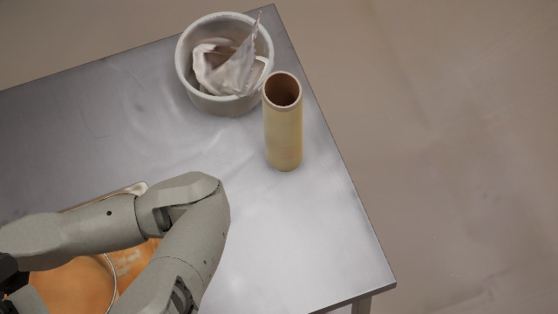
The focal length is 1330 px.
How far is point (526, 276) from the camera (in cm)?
385.3
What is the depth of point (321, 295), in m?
2.95
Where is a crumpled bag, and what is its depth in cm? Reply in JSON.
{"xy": [235, 71], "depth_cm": 304.6}
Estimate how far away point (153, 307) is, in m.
2.18
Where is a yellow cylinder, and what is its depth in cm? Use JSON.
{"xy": [281, 130], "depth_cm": 289.6}
